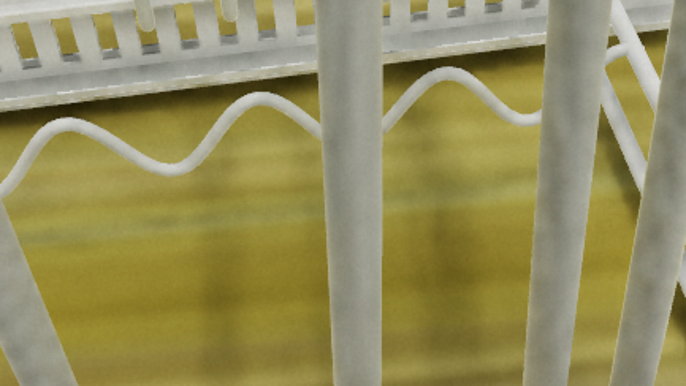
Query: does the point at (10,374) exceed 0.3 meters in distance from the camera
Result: no
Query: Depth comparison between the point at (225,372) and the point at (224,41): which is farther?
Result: the point at (224,41)
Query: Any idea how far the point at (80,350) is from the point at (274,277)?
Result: 0.044 meters
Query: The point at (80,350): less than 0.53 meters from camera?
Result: yes
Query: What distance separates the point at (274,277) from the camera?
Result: 0.246 meters
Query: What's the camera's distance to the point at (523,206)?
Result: 0.257 meters
